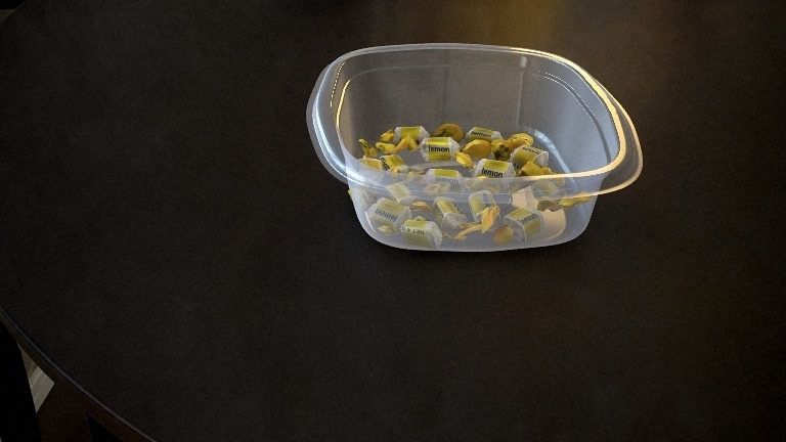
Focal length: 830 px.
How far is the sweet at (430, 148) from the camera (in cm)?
51.8
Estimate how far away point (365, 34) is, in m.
0.692
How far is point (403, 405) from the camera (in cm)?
35.6
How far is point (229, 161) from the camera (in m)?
0.519
